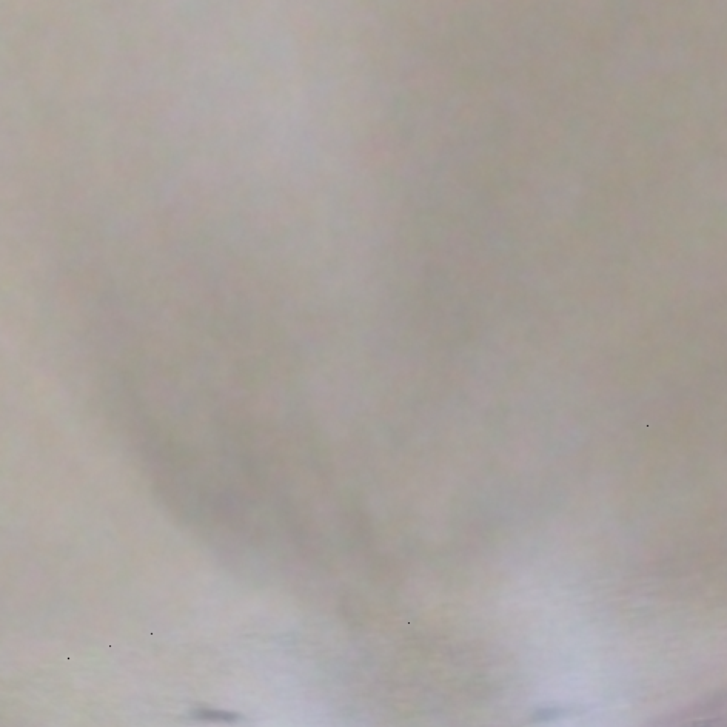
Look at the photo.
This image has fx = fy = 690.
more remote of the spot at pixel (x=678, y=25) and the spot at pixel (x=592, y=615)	The spot at pixel (x=592, y=615)
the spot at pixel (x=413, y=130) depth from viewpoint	69 mm
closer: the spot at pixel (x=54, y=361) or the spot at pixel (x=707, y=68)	The spot at pixel (x=707, y=68)
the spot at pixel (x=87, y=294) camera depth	81 mm
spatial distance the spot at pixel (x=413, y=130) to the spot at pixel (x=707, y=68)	29 mm
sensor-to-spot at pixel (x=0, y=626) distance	135 mm
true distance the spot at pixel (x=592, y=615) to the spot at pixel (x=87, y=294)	111 mm
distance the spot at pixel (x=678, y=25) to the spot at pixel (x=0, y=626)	146 mm
